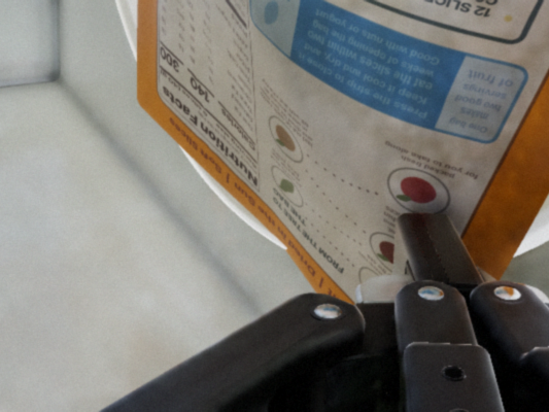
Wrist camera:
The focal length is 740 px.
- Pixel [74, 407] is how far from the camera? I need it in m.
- Approximately 0.221 m.
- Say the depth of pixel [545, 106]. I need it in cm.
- Approximately 14.1 cm.
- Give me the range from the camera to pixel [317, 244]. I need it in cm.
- Approximately 21.5 cm.
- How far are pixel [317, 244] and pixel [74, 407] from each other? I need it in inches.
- Approximately 3.4 in.
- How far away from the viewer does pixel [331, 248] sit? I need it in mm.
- Approximately 211 mm.
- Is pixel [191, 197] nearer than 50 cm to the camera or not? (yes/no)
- Yes.
